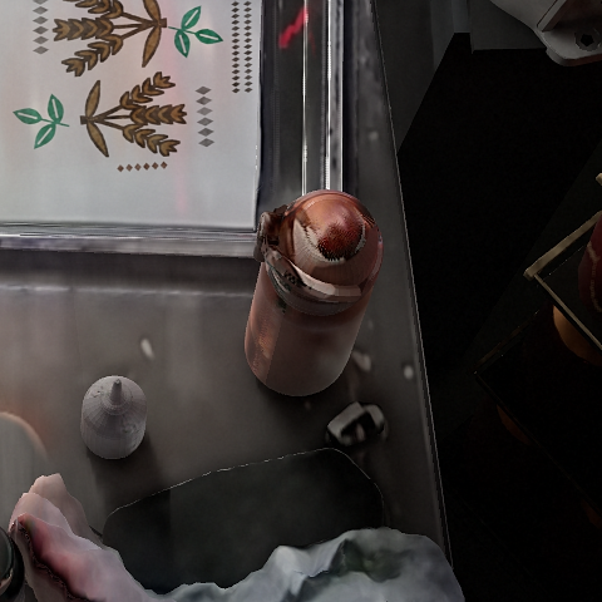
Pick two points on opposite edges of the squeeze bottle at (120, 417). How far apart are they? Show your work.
Physical span ~ 3.8 cm
Endpoints: (81, 415), (146, 419)
Apparent span = sqrt((146 - 81)**2 + (419 - 415)**2) = 65 px
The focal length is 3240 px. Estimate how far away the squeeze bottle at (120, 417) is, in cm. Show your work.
Distance from the camera = focal length * physical span / apparent span = 3240 * 3.8 / 65 = 189.4 cm
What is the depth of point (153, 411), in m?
1.928
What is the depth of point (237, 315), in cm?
194.9
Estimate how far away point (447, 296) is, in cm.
255.6
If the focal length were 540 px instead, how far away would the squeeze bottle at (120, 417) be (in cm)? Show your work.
Distance from the camera = focal length * physical span / apparent span = 540 * 3.8 / 65 = 31.6 cm
